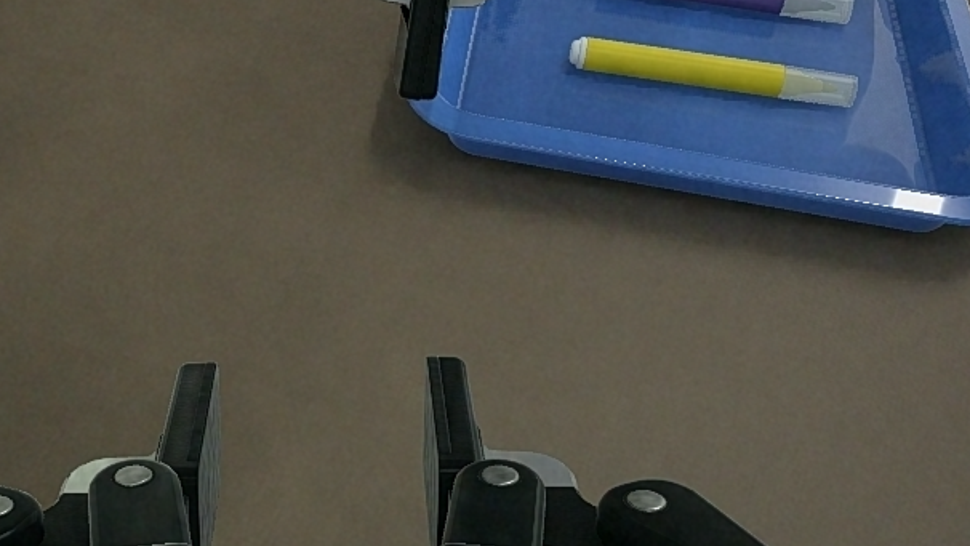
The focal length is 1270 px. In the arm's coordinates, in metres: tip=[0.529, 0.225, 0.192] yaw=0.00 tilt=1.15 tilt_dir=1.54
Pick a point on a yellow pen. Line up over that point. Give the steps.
Yellow pen: at (671, 64)
Where the gripper would land: below the picture
Error right in the picture: about 0.176 m
Error up in the picture: about 0.359 m
Picture right, in the arm's axes = (cos(yaw), sin(yaw)) = (cos(0.00), sin(0.00)) = (1.000, 0.000)
Picture up, in the arm's axes = (-sin(yaw), cos(yaw)) = (0.000, 1.000)
Move = error right * picture right + error up * picture up = 0.176 * (1.000, 0.000) + 0.359 * (0.000, 1.000) = (0.176, 0.359) m
Goal = tip + move = (0.529, 0.225) + (0.176, 0.359) = (0.705, 0.584) m
Distance to move = sqrt(0.176^2 + 0.359^2) = 0.400 m
Lined up to begin with (within 0.02 m)? 0.400 >= 0.02, so no
